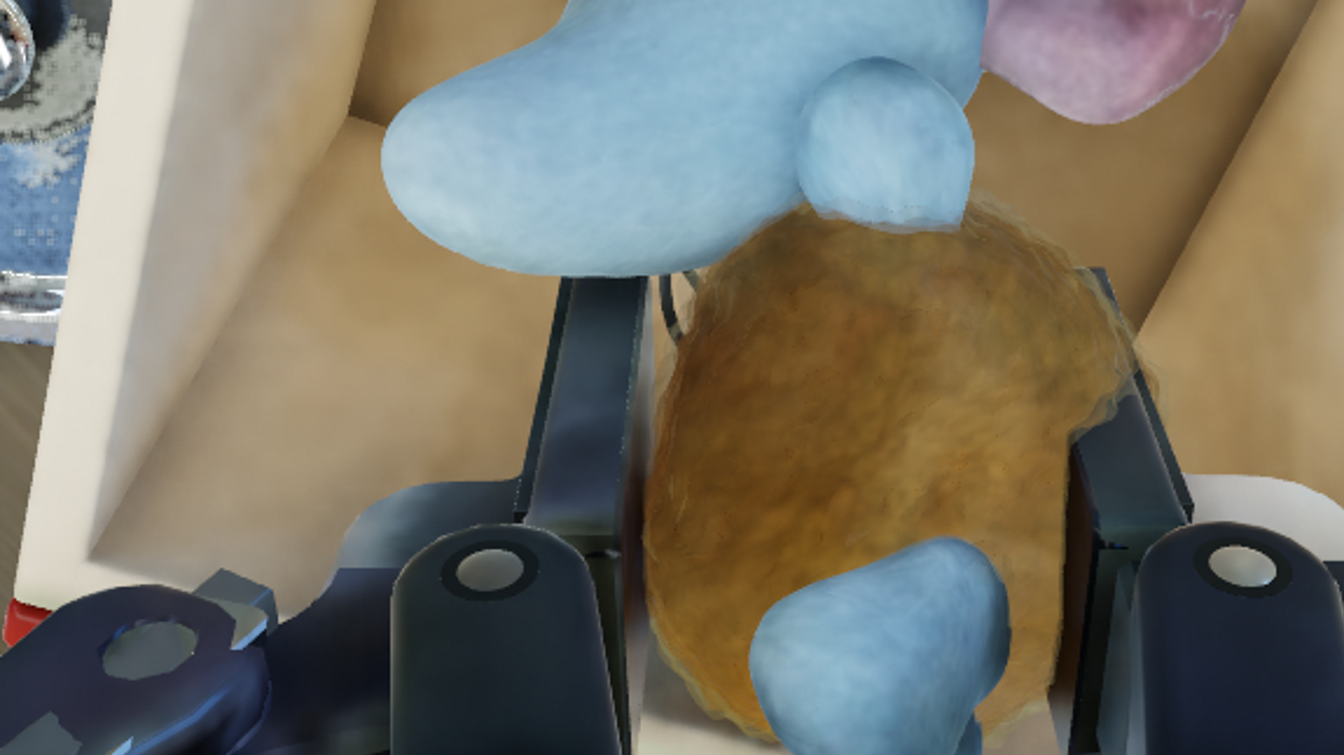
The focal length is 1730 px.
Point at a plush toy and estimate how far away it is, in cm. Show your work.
Position in the image: (856, 230)
Opposite edges: (388, 191), (1142, 347)
Apparent size = sqrt((1142 - 388)^2 + (347 - 191)^2) = 770 px
Actual size ≈ 5.6 cm
Distance from the camera = focal length * actual size / apparent size = 1730 * 5.6 / 770 = 12.6 cm
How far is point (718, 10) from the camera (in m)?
0.129
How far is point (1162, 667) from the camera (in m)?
0.096
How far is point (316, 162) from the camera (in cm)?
19.6
